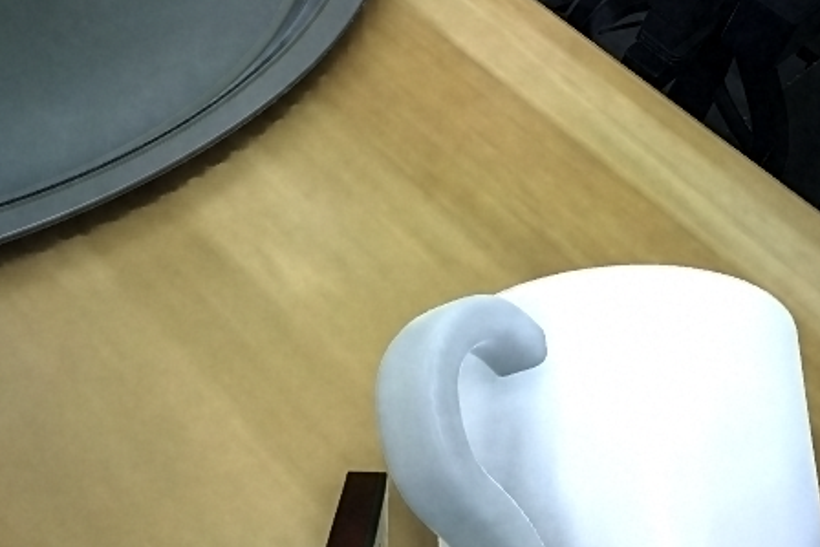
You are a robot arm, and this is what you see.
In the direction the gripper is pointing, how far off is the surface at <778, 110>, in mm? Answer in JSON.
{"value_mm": 290}
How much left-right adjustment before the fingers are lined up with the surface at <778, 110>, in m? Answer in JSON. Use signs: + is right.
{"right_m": 0.136}
